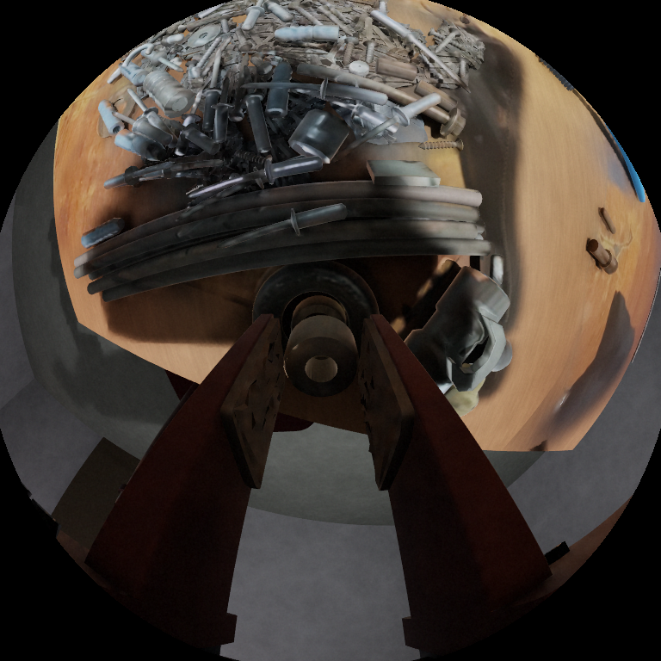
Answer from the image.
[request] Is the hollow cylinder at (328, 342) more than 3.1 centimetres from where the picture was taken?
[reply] Yes
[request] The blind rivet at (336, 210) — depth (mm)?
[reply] 66
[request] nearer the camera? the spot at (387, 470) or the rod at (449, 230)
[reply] spot at (387, 470)
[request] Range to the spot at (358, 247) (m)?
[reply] 0.075
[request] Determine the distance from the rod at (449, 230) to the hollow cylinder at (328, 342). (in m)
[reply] 0.059
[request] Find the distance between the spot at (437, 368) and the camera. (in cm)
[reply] 7.9
